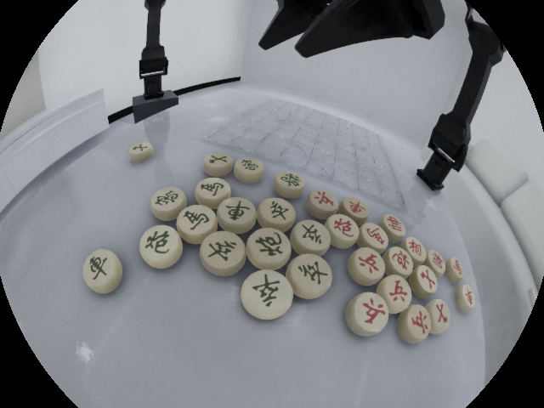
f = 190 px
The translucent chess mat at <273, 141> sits 30.6cm from the camera.
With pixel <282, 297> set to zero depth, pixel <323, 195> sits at 8.7cm.
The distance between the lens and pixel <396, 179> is 30.3cm.
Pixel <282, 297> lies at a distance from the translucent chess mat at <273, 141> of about 25.0cm.
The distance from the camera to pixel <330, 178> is 25.5cm.
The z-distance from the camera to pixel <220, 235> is 14.8cm.
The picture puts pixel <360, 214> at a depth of 19.5cm.
